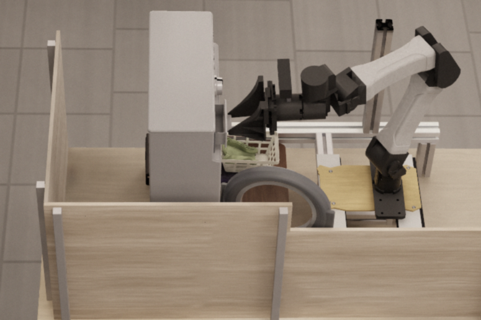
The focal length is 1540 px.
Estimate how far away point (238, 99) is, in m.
5.069
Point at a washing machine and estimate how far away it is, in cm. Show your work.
Pixel: (170, 80)
Edges: (147, 106), (214, 106)
Span in the image = 214 − 147 = 67 px
True span ≈ 13.8 cm
Depth = focal length × true span / span in the image = 1540 × 13.8 / 67 = 317.2 cm
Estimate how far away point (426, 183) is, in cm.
391.3
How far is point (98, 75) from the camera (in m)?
5.096
